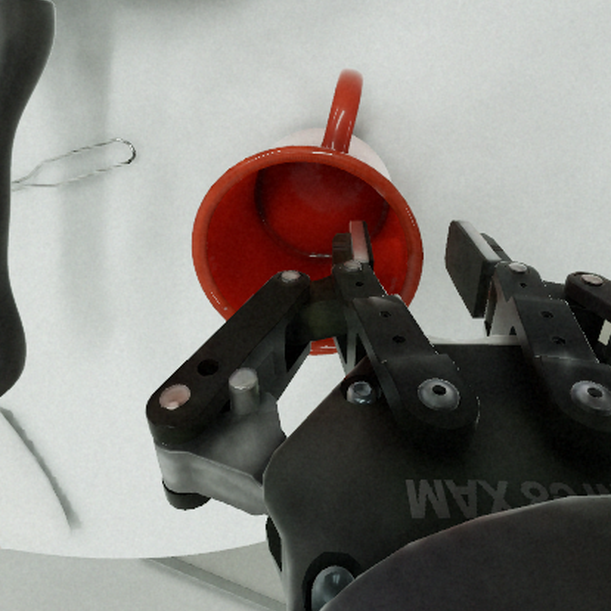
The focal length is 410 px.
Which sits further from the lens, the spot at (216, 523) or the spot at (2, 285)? The spot at (216, 523).
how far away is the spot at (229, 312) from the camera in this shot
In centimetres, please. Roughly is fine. 18 centimetres.
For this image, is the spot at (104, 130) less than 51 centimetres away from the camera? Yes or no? Yes.
